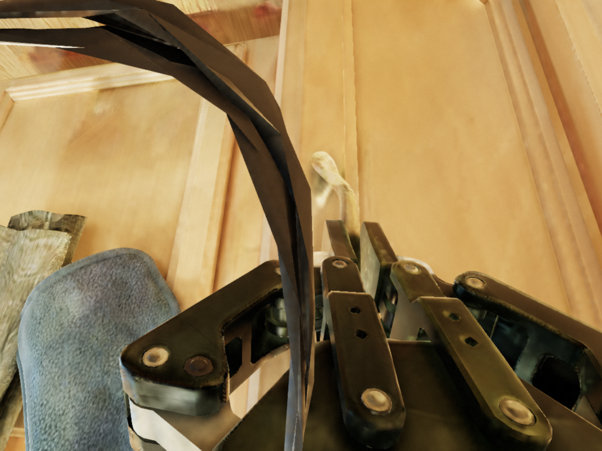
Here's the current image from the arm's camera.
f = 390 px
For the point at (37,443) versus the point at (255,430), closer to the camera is the point at (255,430).
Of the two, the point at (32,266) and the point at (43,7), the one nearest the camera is the point at (43,7).
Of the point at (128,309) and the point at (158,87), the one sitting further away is the point at (158,87).
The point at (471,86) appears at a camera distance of 37.7cm.
